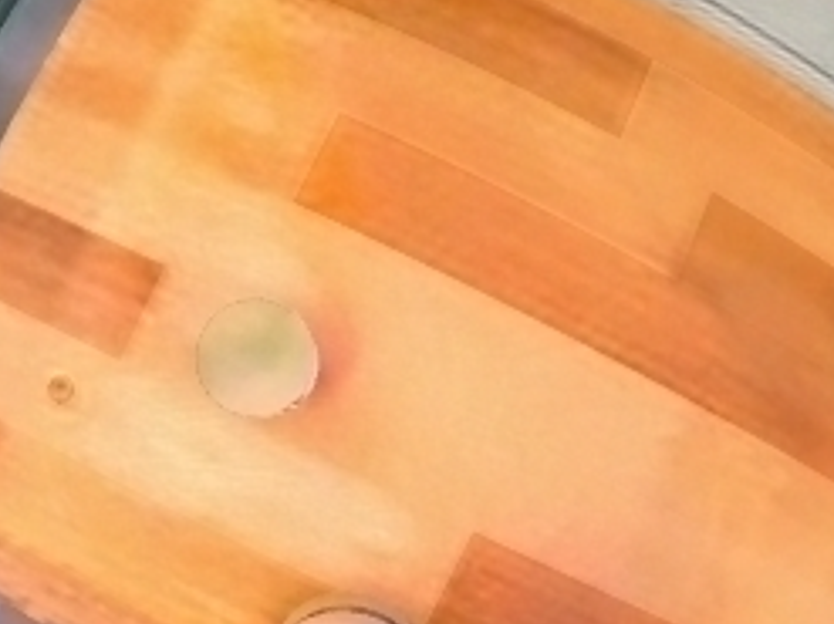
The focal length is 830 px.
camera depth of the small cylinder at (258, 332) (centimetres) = 19
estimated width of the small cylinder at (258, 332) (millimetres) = 28
